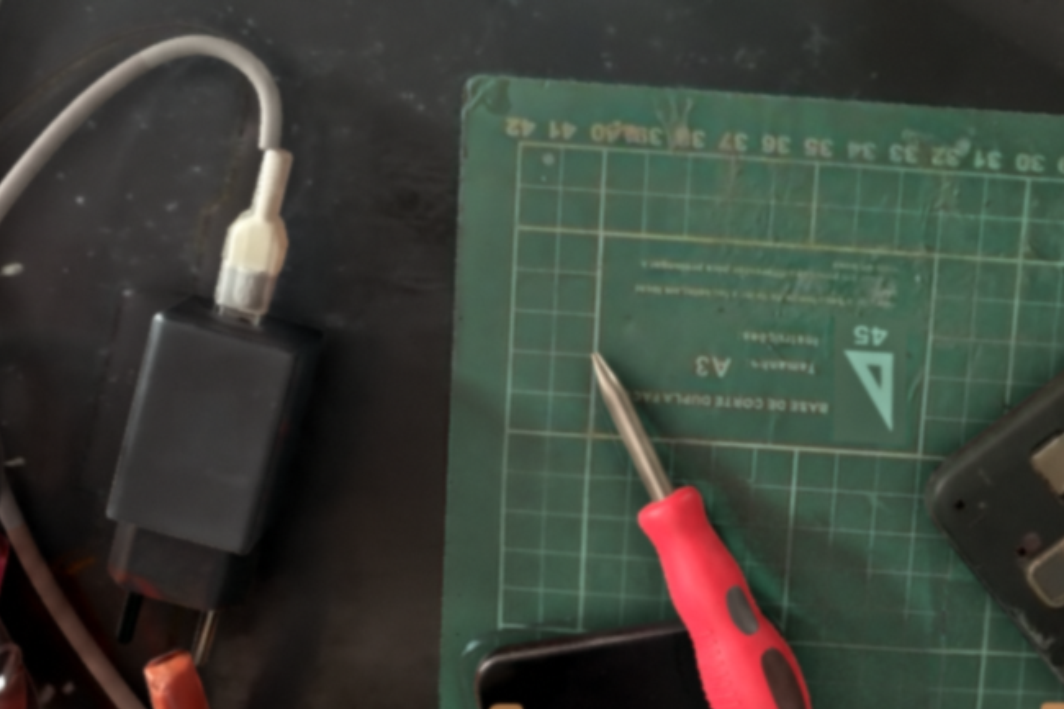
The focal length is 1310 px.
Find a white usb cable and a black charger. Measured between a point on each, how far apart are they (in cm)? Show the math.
White usb cable: pixel (247, 292), depth ~ 30.3 cm
Black charger: pixel (211, 390), depth ~ 29.8 cm
Gap across the image ~ 2.3 cm
Depth gap = 30.3 - 29.8 = 0.5 cm
Straight-line distance = sqrt(gap across the image**2 + depth gap**2) = sqrt(2.3**2 + 0.5**2) = 2.4 cm
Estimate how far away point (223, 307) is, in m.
0.306
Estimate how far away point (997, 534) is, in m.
0.316
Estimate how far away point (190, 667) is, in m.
0.292
